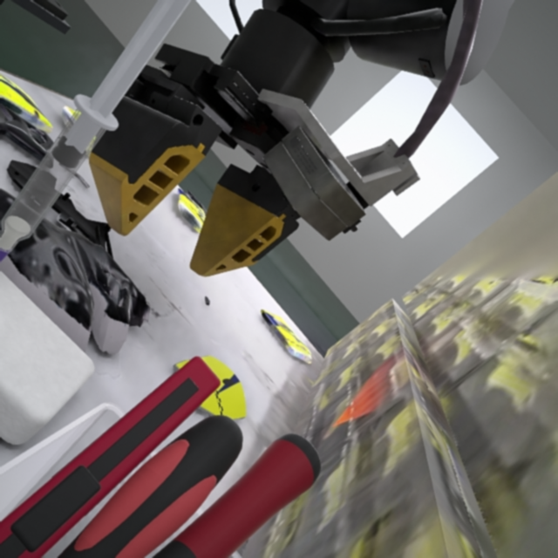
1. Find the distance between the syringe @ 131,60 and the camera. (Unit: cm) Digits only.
16.5
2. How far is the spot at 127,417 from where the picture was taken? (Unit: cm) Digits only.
12.5
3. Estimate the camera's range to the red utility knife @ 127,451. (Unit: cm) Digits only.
12.1
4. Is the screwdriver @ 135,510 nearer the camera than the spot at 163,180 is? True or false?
true
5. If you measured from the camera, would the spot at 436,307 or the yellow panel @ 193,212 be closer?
spot at 436,307
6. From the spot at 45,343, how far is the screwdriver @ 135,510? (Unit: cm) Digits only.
10.3
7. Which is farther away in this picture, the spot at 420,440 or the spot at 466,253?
spot at 466,253
